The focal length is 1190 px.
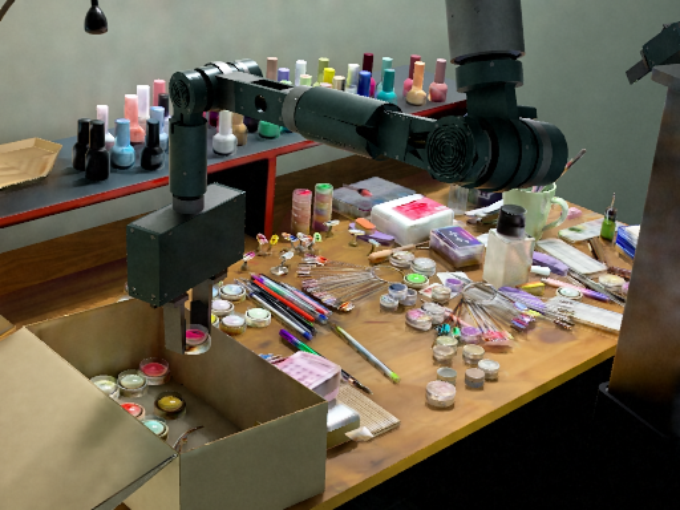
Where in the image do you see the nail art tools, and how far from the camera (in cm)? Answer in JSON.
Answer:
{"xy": [522, 308], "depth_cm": 168.0}

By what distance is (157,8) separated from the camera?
74.83 inches

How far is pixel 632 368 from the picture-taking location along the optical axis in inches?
57.97

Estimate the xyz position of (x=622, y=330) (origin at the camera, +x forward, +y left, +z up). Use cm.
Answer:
(147.9, -35.1, -9.3)

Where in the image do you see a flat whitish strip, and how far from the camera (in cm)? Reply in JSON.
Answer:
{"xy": [565, 253], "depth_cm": 193.3}

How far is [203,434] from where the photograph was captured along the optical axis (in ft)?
4.594

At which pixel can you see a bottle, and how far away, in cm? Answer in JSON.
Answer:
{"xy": [506, 271], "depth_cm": 179.4}

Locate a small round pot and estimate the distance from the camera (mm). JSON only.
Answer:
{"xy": [235, 319], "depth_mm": 1632}

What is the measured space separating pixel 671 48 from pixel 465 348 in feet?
2.092

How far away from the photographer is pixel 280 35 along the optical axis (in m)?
2.106

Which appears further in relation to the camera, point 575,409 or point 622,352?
point 575,409

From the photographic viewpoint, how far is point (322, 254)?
6.193 feet

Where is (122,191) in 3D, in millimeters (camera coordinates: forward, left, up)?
(1658, 302, 88)

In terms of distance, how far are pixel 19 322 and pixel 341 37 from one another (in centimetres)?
89.1

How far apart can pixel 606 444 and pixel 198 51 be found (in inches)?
37.12

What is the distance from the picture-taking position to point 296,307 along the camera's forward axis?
5.577ft

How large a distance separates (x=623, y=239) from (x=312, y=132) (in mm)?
978

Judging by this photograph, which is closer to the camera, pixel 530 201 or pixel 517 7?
pixel 517 7

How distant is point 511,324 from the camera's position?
1.719 metres

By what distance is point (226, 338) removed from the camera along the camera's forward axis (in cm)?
139.8

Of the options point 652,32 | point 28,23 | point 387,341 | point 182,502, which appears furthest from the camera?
point 652,32
